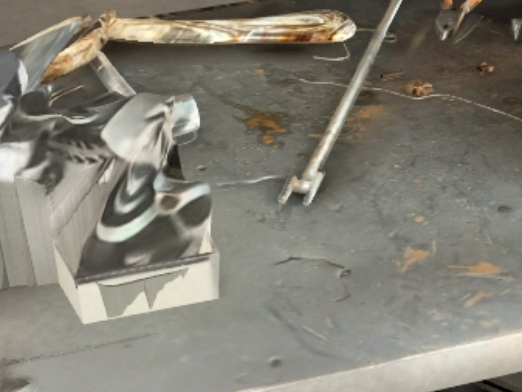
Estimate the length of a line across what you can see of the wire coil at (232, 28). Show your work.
Physical span ≈ 30.6 cm
Opposite edges: (108, 31), (354, 26)
Span in pixels = √((354 − 108)² + (31 − 26)²) = 246 px
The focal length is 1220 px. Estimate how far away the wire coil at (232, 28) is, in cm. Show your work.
Depth = focal length × physical span / span in pixels = 1220 × 30.6 / 246 = 151.8 cm
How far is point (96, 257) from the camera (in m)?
1.05
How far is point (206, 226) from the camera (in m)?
1.07
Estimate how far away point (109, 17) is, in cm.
162.6
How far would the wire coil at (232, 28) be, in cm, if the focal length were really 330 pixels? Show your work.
Depth = focal length × physical span / span in pixels = 330 × 30.6 / 246 = 41.0 cm
